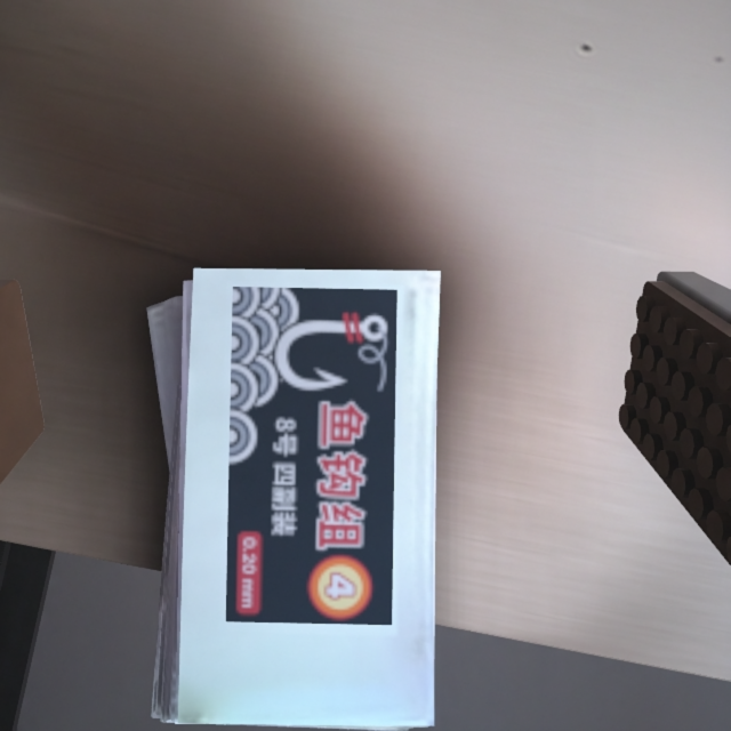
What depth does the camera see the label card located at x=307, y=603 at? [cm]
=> 12.9 cm
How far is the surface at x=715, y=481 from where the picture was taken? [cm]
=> 7.1 cm
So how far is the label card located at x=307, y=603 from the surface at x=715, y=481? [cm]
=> 7.9 cm
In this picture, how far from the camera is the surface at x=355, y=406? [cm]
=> 13.0 cm
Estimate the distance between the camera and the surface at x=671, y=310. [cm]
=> 8.1 cm
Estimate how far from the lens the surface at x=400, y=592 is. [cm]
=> 12.9 cm
